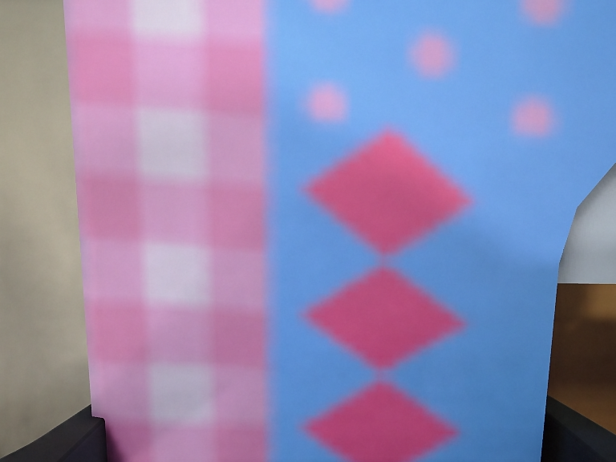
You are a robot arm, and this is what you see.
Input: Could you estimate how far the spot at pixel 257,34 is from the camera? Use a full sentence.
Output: The distance between the camera and the spot at pixel 257,34 comes out to 9.8 centimetres.
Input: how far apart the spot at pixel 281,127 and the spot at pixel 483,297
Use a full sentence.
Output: In the real scene, the spot at pixel 281,127 and the spot at pixel 483,297 are separated by 3.9 centimetres, point to point.
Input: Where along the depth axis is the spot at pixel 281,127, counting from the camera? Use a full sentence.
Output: The spot at pixel 281,127 appears at a camera distance of 10.1 centimetres.
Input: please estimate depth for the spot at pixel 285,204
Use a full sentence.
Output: The camera is separated from the spot at pixel 285,204 by 10.4 centimetres.
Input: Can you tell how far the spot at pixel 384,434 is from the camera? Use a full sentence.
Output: From where the picture was taken, the spot at pixel 384,434 is about 11.2 centimetres away.
